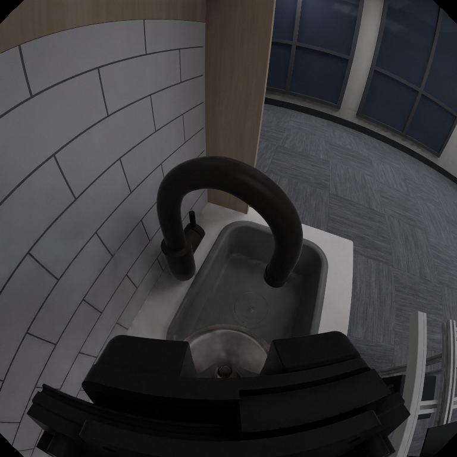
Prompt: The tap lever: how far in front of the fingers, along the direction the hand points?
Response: 6.1in.

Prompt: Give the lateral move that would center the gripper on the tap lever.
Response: Left by 1.4in.

